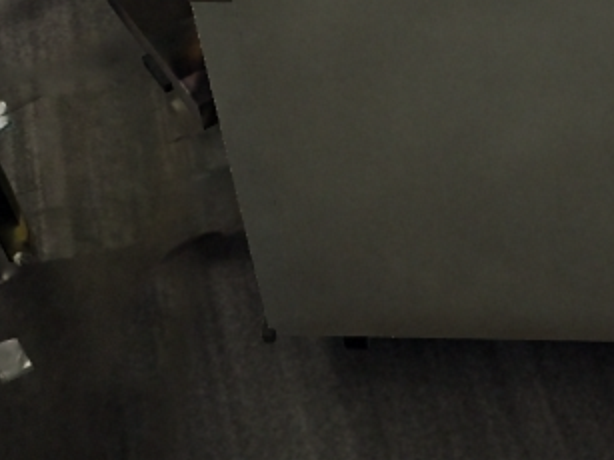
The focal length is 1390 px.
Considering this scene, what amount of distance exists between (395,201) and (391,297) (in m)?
0.22

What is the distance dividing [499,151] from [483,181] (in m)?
0.06

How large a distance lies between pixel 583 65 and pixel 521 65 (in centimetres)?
6.1

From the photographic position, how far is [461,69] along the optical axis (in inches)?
54.12

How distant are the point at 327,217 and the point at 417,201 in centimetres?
11.2

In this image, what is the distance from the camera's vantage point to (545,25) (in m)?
1.31

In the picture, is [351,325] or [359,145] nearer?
[359,145]

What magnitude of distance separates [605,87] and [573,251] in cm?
31.1

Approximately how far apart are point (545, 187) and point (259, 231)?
0.35m

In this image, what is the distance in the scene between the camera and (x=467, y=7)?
4.256 feet

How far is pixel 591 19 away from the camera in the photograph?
4.248 feet

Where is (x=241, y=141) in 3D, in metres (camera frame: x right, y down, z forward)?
(-0.071, -0.096, 1.508)

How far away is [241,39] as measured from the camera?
4.481ft

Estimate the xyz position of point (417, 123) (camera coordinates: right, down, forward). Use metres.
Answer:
(0.115, -0.112, 1.455)

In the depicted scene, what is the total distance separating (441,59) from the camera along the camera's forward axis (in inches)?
53.72

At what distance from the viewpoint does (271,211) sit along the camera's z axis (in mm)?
1618

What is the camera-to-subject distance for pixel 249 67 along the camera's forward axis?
4.601ft

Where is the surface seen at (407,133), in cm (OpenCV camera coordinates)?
(10.6, -10.3, 147.2)

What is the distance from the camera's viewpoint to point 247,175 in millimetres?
1561
